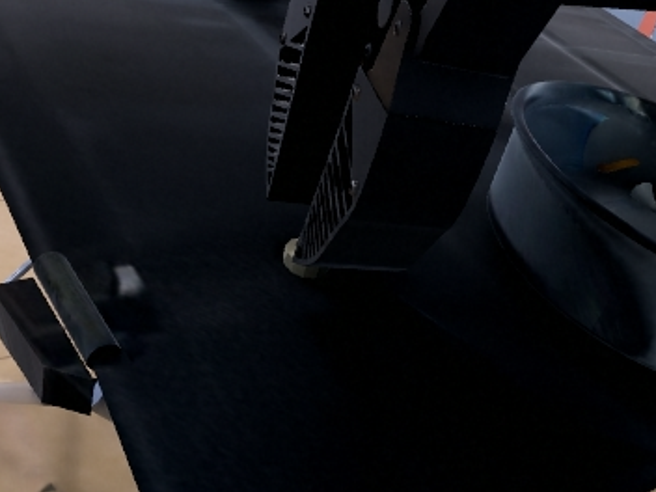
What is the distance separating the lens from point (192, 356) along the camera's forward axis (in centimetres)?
19.0

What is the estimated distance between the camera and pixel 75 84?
28.8cm

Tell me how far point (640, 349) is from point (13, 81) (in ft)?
0.748

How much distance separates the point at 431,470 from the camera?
0.179m

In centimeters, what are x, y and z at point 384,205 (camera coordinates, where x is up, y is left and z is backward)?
(0.9, -1.3, -17.5)

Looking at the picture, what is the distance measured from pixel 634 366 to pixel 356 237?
11.4 centimetres

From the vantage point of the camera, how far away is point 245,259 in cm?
22.9

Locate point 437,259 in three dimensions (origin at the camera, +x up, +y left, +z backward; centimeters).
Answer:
(-0.5, -3.8, -25.8)

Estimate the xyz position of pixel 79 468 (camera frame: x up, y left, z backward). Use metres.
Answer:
(-0.226, 0.250, -0.784)

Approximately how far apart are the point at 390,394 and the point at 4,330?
9.8 centimetres

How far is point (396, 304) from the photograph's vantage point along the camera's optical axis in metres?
0.231

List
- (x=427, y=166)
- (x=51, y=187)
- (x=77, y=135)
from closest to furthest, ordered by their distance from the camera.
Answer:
1. (x=427, y=166)
2. (x=51, y=187)
3. (x=77, y=135)

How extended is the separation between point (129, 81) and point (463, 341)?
0.543 feet

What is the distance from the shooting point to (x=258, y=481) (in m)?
0.164

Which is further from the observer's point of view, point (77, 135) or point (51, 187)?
point (77, 135)

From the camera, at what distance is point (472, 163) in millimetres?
172

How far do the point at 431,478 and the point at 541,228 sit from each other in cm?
10.5

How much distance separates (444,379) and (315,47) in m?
0.096

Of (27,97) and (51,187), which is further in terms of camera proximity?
(27,97)

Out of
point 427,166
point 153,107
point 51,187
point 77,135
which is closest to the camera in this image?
point 427,166

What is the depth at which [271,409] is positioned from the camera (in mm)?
182

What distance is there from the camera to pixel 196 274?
0.217 meters
